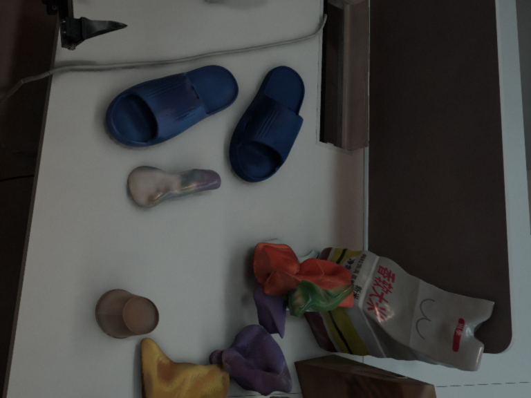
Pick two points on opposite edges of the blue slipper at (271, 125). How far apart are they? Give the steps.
True span ≈ 11.0 cm
Edge pixels: (244, 112), (295, 138)
Span in pixels = sqrt((295 - 244)^2 + (138 - 112)^2) = 57 px
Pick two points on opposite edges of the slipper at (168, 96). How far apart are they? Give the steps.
True span ≈ 9.5 cm
Edge pixels: (162, 77), (181, 132)
Span in pixels = sqrt((181 - 162)^2 + (132 - 77)^2) = 58 px
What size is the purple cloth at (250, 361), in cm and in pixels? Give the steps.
True span ≈ 11.1 cm
Edge pixels: (234, 340), (273, 391)
Span in pixels = sqrt((273 - 234)^2 + (391 - 340)^2) = 64 px
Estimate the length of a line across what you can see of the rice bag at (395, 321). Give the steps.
True span ≈ 15.7 cm
Edge pixels: (387, 357), (407, 272)
Span in pixels = sqrt((407 - 387)^2 + (357 - 272)^2) = 87 px
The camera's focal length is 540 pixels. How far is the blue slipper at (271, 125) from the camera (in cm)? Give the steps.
Depth = focal length * true span / span in pixels = 540 * 11.0 / 57 = 104.2 cm
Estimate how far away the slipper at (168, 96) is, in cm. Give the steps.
Depth = focal length * true span / span in pixels = 540 * 9.5 / 58 = 88.4 cm
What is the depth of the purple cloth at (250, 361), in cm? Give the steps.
Depth = focal length * true span / span in pixels = 540 * 11.1 / 64 = 93.7 cm
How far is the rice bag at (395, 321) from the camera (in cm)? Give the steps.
Depth = focal length * true span / span in pixels = 540 * 15.7 / 87 = 97.4 cm
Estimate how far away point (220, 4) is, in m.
1.059
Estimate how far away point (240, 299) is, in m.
0.982
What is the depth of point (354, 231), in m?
1.184
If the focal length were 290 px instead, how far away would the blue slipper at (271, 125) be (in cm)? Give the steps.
Depth = focal length * true span / span in pixels = 290 * 11.0 / 57 = 56.0 cm
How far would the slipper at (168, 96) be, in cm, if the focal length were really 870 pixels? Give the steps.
Depth = focal length * true span / span in pixels = 870 * 9.5 / 58 = 142.5 cm
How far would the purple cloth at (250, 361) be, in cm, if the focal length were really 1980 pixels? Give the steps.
Depth = focal length * true span / span in pixels = 1980 * 11.1 / 64 = 343.4 cm
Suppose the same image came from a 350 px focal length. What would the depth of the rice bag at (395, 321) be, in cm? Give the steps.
Depth = focal length * true span / span in pixels = 350 * 15.7 / 87 = 63.2 cm
